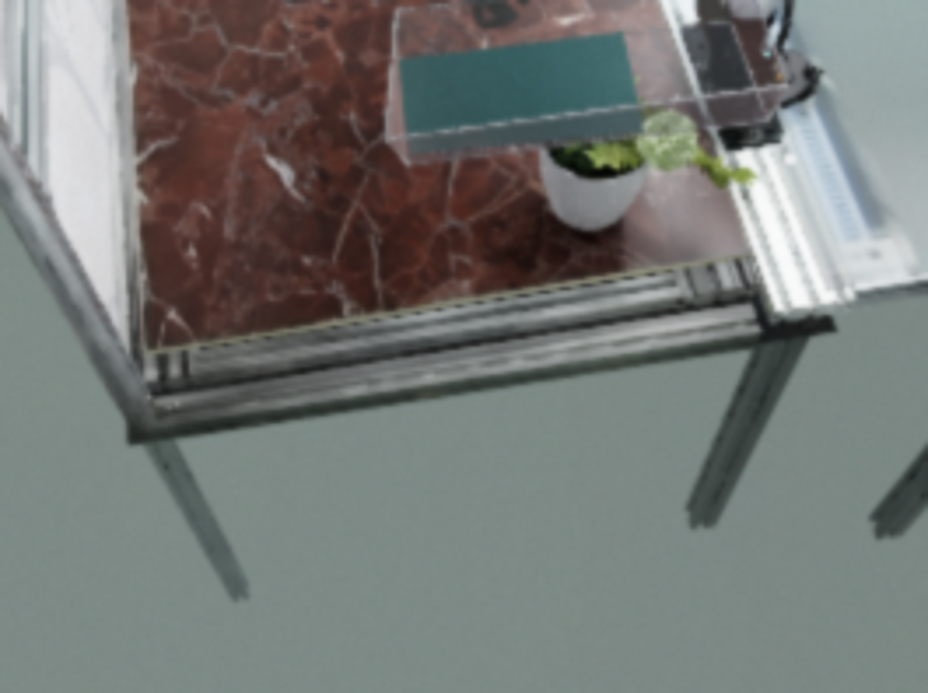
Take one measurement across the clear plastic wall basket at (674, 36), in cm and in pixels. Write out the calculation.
Actual size ≈ 33.2 cm
Edges: (389, 88), (773, 42)
Size in the image = sqrt((773 - 389)^2 + (88 - 42)^2) = 387 px
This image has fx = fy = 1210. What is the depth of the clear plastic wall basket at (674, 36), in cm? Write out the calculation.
Depth = focal length * actual size / size in the image = 1210 * 33.2 / 387 = 103.8 cm
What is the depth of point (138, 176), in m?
1.53
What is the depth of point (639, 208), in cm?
142.3
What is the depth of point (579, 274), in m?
1.39
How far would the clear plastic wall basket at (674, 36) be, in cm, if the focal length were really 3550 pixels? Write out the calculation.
Depth = focal length * actual size / size in the image = 3550 * 33.2 / 387 = 304.5 cm
